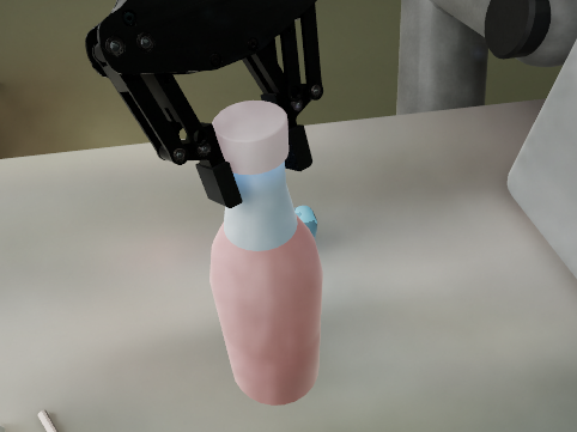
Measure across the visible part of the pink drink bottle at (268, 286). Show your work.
Physical size ≈ 5.9 cm
Opposite edges: (214, 300), (323, 273)
Apparent size = √((323 − 214)² + (300 − 273)²) = 112 px
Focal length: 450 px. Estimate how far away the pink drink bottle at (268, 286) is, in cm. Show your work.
Distance = focal length × physical size ÷ apparent size = 450 × 5.9 ÷ 112 = 23.7 cm
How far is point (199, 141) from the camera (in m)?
0.170
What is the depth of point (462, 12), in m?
0.731
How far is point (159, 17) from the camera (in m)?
0.146
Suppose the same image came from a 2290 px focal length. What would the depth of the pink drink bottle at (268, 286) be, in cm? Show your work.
Distance = focal length × physical size ÷ apparent size = 2290 × 5.9 ÷ 112 = 120.6 cm
